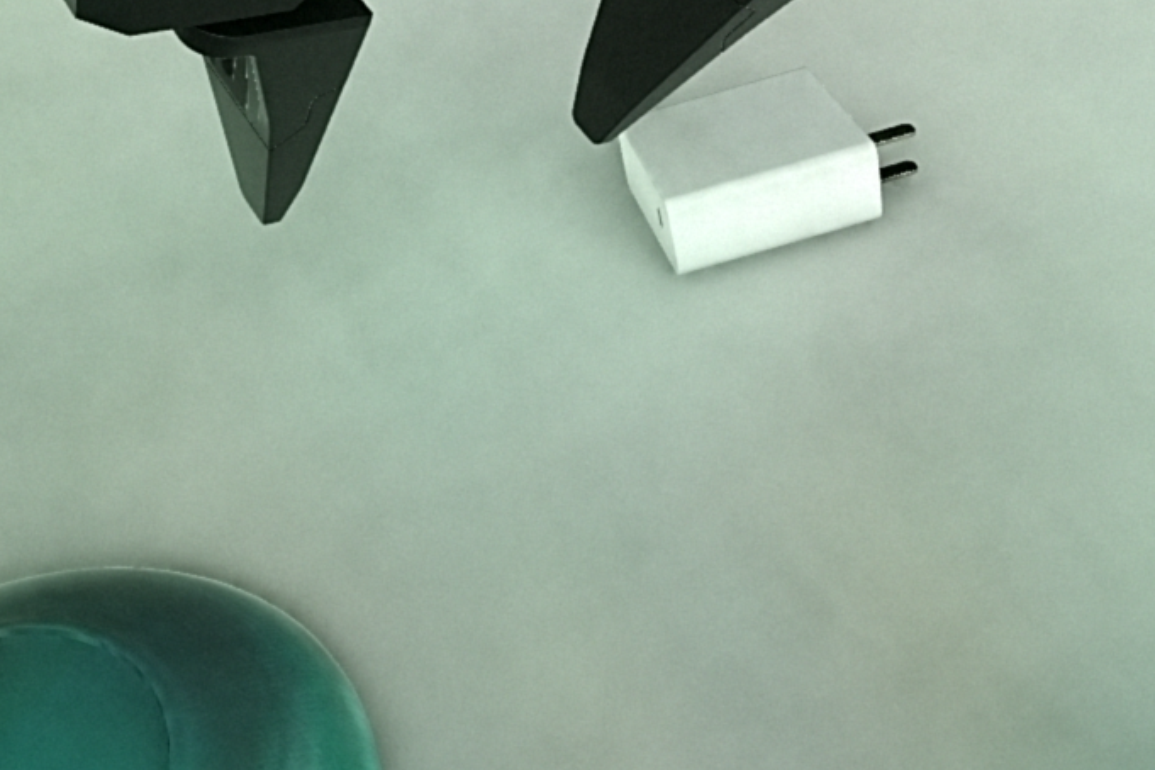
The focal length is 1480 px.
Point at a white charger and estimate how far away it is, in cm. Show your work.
Pixel: (747, 134)
Edges: (637, 200), (904, 123)
Size in pixels = sqrt((904 - 637)^2 + (200 - 123)^2) = 278 px
Real size ≈ 8.0 cm
Distance from the camera = focal length * real size / size in pixels = 1480 * 8.0 / 278 = 42.6 cm
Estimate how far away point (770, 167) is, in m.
0.42
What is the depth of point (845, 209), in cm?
42.5
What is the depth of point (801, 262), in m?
0.42
